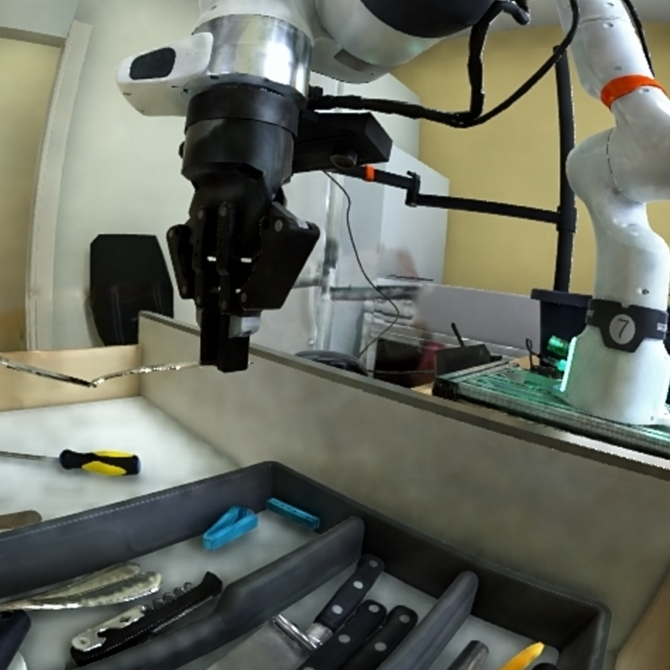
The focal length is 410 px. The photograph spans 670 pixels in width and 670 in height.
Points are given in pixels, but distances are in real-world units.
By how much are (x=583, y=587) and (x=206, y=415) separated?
1.571 ft

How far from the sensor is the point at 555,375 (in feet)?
2.067

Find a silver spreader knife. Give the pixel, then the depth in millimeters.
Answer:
[23, 368], 155 millimeters

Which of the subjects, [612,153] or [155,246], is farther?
[155,246]

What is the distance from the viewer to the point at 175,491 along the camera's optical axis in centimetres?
30.9

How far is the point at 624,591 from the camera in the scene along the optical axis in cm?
20.7

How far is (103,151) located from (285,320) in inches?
49.37

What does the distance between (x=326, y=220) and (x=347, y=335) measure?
0.550 m

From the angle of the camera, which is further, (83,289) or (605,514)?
(83,289)

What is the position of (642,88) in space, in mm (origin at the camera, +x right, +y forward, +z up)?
(389, 345, 298)

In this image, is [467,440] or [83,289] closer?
[467,440]

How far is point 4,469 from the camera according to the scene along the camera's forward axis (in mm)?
346

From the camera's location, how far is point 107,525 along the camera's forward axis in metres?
0.256

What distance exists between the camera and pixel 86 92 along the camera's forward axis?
144.0 centimetres

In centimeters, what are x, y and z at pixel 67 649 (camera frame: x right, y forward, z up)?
(-16.1, 16.3, -19.9)

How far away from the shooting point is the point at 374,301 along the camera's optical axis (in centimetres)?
181.6

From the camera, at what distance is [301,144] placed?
298mm

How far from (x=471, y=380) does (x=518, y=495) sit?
1.086 feet
